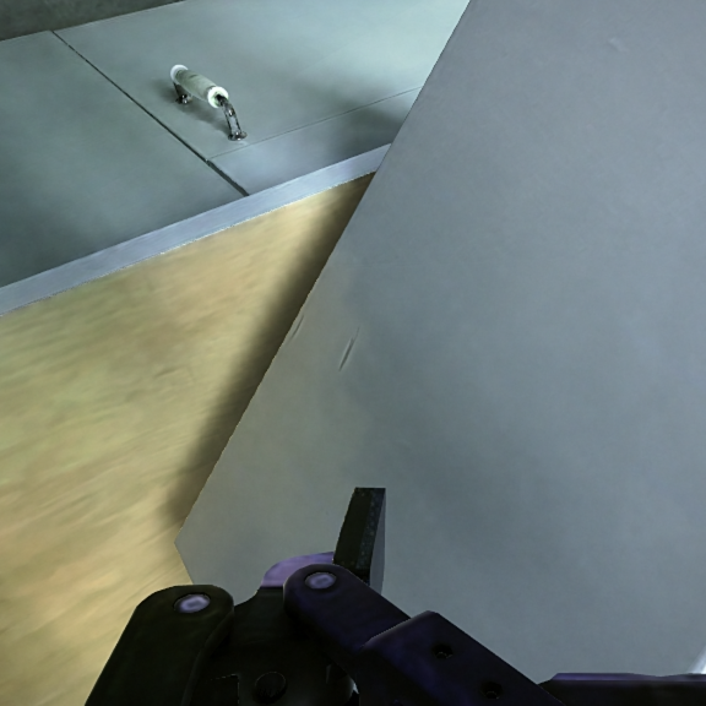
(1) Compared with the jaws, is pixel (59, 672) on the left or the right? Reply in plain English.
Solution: In the photo, pixel (59, 672) is found to the left of the gripper.
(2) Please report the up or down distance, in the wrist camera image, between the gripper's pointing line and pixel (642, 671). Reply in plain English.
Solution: For the arm to point straight at pixel (642, 671), its up/down shift in the gripper's own frame is 6.7 centimeters down.
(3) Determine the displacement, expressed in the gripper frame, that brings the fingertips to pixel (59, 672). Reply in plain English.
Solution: In the end effector's own frame, reaching pixel (59, 672) takes a move of 28.6 centimeters left, 23.5 centimeters down and 25.1 centimeters forward.
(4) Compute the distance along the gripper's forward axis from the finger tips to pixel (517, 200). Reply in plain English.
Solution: In the gripper's forward direction, the gap from the tips to pixel (517, 200) measures 13.8 centimeters.
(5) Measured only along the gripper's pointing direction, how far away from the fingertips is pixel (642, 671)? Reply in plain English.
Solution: Along the gripper's pointing direction, pixel (642, 671) lies ahead of the fingertips by 2.5 centimeters.
